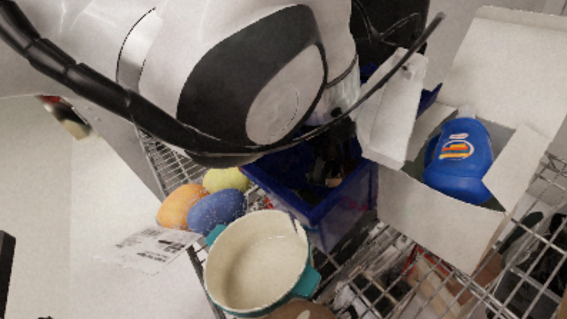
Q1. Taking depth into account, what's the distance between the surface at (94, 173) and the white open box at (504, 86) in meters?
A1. 2.09

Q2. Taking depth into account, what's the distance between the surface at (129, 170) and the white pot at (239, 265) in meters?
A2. 1.64

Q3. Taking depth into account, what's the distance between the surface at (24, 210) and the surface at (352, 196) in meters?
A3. 2.04

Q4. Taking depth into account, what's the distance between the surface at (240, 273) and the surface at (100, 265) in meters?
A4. 1.28

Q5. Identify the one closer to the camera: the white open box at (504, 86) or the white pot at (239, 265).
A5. white open box

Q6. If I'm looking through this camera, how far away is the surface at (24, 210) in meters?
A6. 1.84

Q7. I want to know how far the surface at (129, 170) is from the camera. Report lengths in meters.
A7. 1.87

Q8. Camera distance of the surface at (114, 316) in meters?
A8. 1.27

